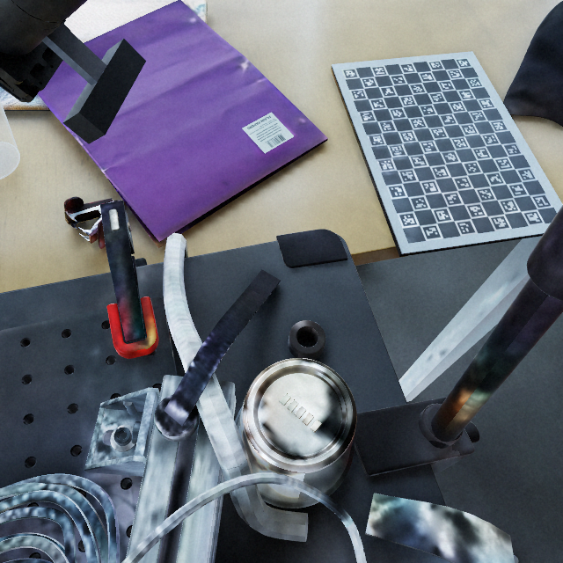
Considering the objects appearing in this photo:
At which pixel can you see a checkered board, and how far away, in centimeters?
(452, 137), 61.4 centimeters

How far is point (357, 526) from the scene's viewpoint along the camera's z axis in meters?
0.30

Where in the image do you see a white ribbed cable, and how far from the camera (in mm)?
[176,313], 316 mm

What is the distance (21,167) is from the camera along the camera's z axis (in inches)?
22.43

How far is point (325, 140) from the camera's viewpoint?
1.983 feet

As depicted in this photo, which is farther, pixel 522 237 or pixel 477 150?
pixel 477 150

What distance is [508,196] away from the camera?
1.875ft

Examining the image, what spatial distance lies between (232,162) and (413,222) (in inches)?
8.08

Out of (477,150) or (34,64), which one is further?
(477,150)

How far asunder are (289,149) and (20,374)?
1.242ft

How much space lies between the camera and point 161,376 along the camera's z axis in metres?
0.33

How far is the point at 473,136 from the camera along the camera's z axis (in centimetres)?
61.6

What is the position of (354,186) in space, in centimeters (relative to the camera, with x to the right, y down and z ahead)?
(8.2, -10.5, 57.8)

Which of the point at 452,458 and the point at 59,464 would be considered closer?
the point at 59,464

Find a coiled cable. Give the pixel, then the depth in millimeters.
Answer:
(73, 499), 275 millimeters

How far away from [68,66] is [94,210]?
0.22 meters

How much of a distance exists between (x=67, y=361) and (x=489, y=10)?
76.2 cm

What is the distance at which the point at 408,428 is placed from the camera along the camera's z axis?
12.74 inches

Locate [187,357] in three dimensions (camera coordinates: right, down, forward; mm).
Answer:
(-50, 41, 278)

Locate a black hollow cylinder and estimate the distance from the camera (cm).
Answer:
(320, 337), 34.6 cm

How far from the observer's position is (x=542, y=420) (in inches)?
47.51
